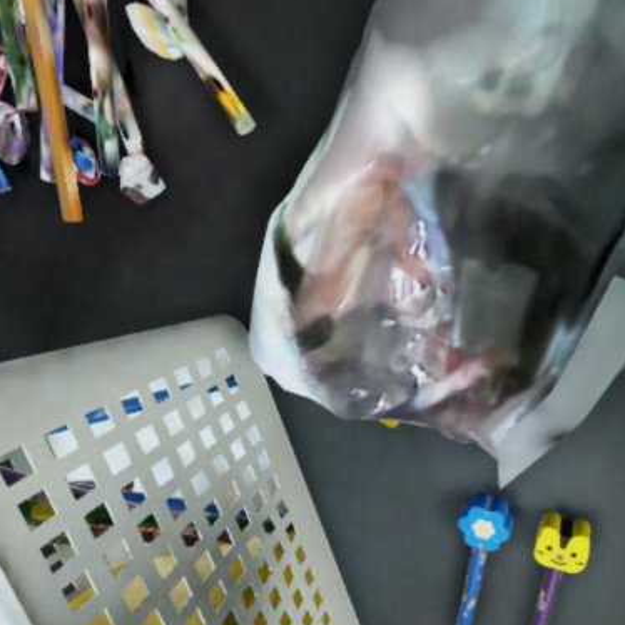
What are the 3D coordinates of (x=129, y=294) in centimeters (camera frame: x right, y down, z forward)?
(-8.8, -0.5, 30.8)

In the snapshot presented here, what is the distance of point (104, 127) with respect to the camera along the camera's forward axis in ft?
0.877

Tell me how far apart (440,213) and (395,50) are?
51 millimetres

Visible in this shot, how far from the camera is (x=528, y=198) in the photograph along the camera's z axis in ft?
0.640

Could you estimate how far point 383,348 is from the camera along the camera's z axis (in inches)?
8.29

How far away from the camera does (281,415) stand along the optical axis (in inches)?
11.19

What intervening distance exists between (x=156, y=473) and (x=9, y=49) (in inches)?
7.88

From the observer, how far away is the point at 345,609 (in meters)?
0.277

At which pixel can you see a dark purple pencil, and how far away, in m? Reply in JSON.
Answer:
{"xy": [565, 537], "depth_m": 0.214}

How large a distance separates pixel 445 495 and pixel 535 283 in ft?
0.372

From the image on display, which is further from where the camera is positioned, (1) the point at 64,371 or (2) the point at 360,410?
(2) the point at 360,410

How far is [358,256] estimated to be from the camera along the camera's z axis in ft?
0.696

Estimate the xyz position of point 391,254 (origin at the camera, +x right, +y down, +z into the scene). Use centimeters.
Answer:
(3.1, -2.0, 21.1)

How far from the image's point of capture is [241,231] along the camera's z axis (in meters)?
0.273

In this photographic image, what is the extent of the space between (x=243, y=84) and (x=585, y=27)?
5.38 inches

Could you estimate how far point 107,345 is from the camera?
0.210 metres
